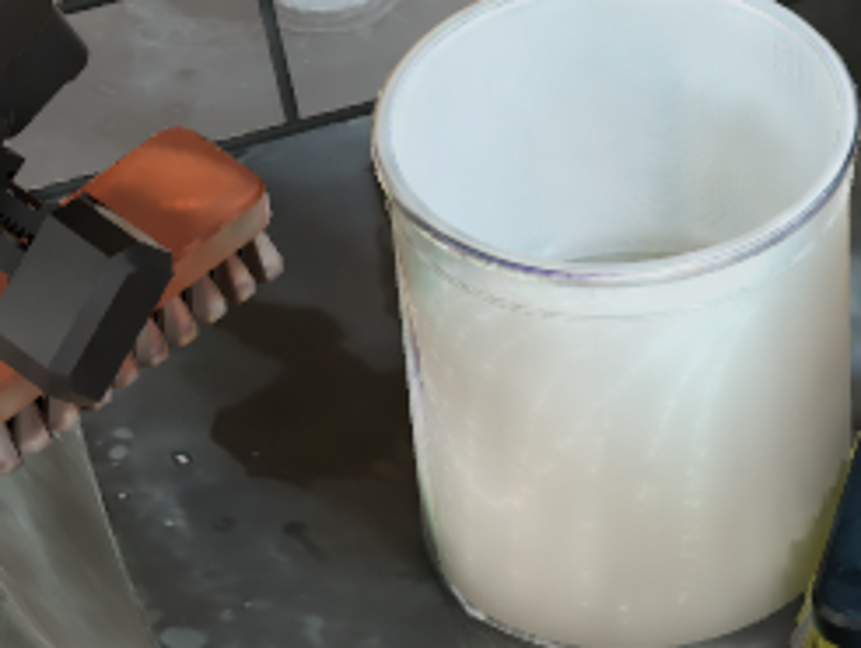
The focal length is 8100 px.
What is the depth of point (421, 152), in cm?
301.3
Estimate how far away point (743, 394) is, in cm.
295.7
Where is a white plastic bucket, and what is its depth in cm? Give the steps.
Position in the image: (519, 152)
Edge pixels: (403, 308), (850, 308)
Size in pixels = 850 − 403 = 447 px
Actual size ≈ 16.5 cm
Depth = focal length × actual size / size in pixels = 8100 × 16.5 / 447 = 299.0 cm
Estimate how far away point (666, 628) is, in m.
3.018
